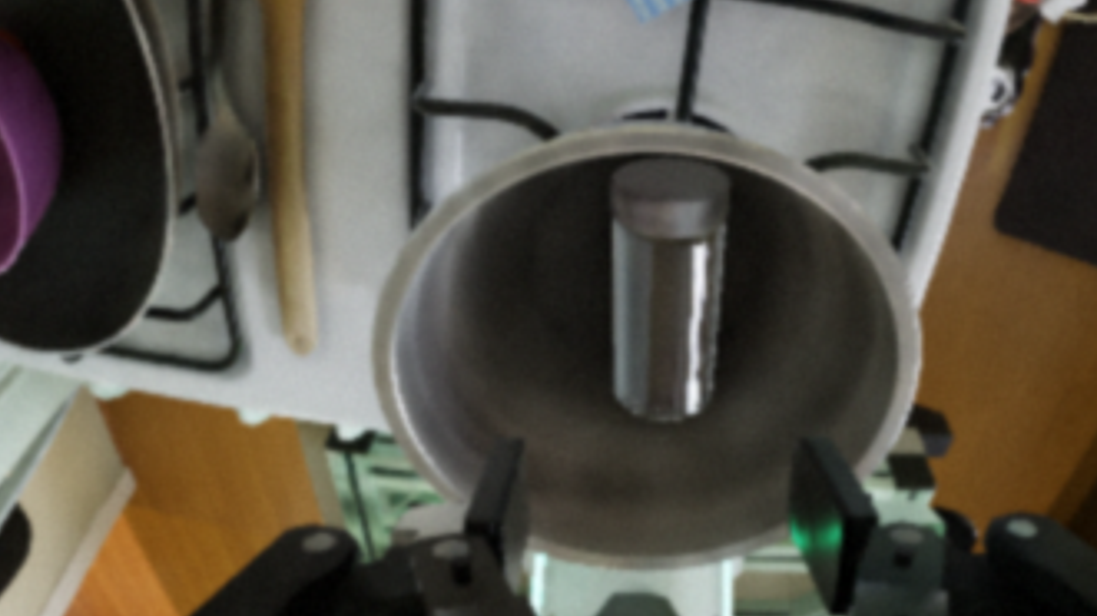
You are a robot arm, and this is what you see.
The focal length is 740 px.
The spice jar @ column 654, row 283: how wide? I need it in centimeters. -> 3.9
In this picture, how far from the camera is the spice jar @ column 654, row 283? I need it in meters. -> 0.263
